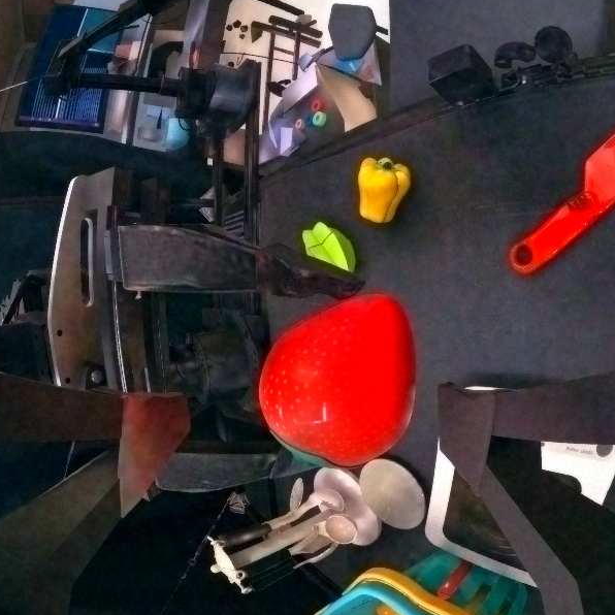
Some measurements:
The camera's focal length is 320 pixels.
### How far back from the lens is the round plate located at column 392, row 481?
13.1 inches

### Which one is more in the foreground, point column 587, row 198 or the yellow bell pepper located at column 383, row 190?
Point column 587, row 198

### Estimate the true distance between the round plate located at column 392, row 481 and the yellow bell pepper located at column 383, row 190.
12.5 inches

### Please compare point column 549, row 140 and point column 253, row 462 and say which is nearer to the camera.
Point column 253, row 462

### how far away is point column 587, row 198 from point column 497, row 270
3.7 inches

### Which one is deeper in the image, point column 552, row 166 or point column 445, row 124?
Point column 445, row 124

